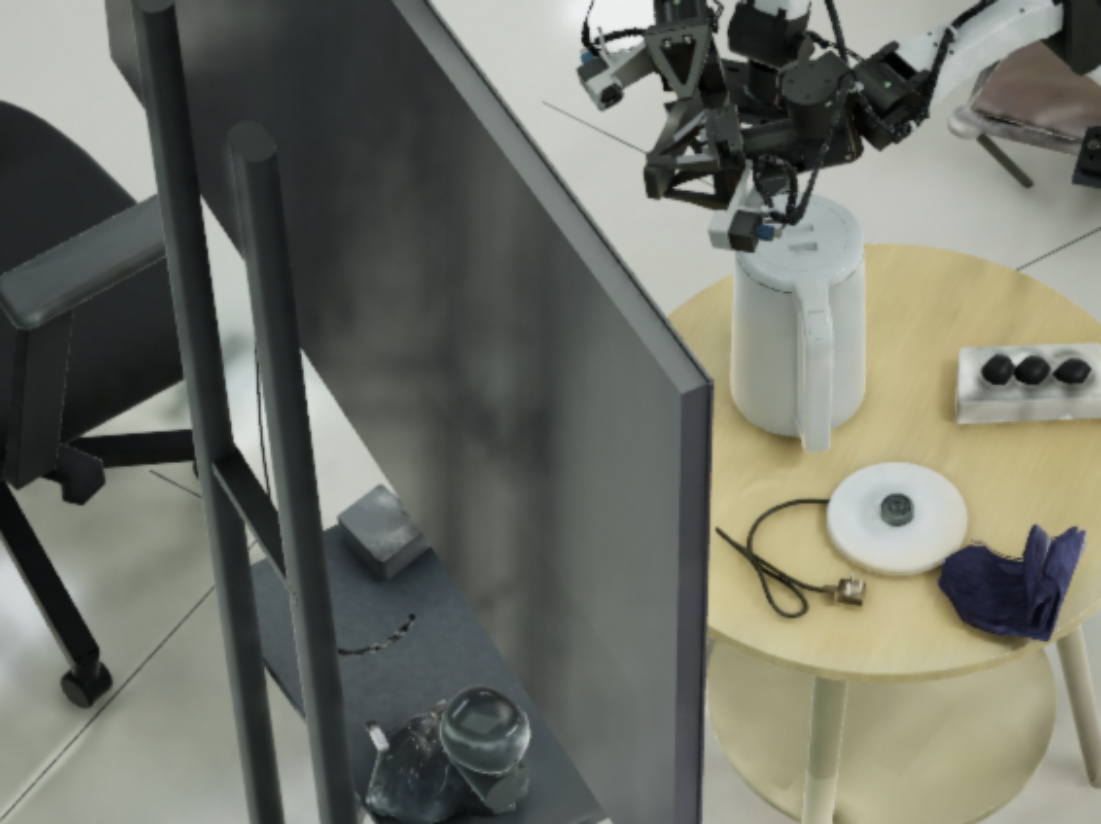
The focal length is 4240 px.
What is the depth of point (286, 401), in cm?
381.8
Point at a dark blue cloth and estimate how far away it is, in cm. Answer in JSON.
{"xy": [1020, 589], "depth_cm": 434.6}
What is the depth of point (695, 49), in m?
4.336
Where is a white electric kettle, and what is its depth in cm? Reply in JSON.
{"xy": [817, 333], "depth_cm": 432.8}
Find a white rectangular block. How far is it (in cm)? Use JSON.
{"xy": [1076, 383], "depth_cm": 452.0}
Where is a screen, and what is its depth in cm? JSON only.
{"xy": [576, 401], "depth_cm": 353.9}
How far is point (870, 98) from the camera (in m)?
4.293
